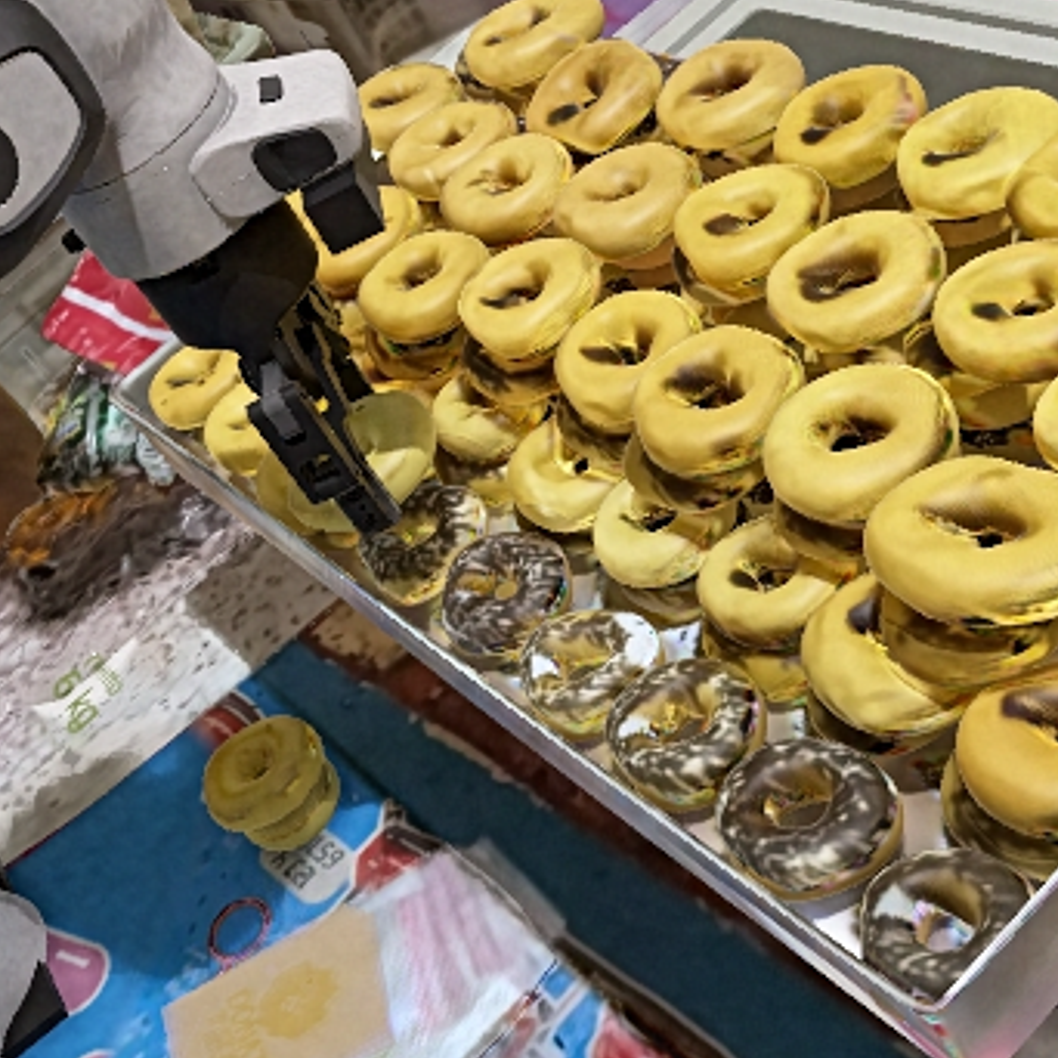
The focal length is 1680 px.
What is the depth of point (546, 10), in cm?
100.3
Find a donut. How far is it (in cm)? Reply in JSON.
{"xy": [768, 363], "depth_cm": 72.8}
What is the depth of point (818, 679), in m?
0.672
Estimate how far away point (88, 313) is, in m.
1.398
